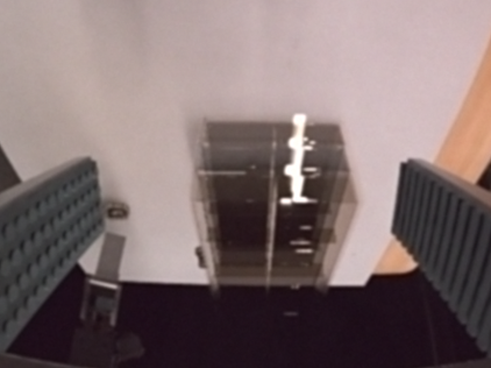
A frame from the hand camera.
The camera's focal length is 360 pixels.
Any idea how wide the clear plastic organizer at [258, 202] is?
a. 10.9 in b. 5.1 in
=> b
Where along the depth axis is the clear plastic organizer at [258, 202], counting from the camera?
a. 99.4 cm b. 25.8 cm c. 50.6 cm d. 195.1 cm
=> b
